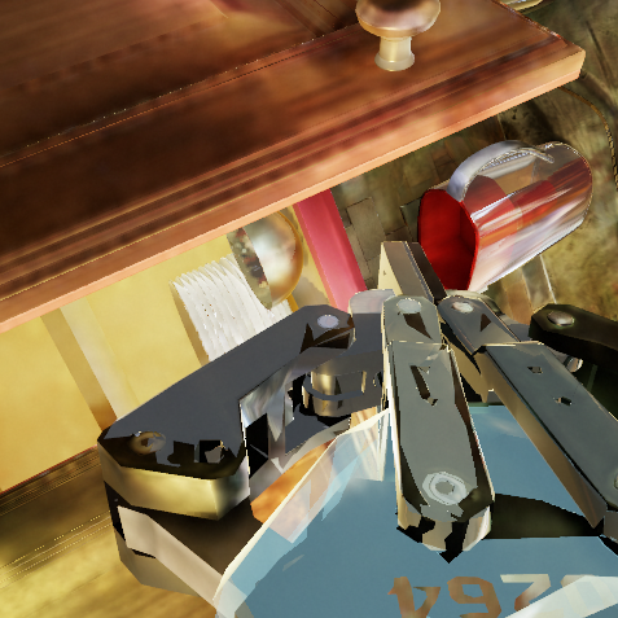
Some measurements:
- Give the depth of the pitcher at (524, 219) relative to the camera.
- It's about 875 millimeters away.
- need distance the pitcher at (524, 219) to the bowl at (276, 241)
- Close to 471 millimeters.
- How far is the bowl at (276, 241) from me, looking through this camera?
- Looks like 568 millimeters.
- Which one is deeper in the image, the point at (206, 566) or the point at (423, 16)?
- It would be the point at (423, 16).
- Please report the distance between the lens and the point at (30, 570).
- Close to 516 millimeters.
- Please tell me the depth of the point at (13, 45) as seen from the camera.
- It's about 255 millimeters away.
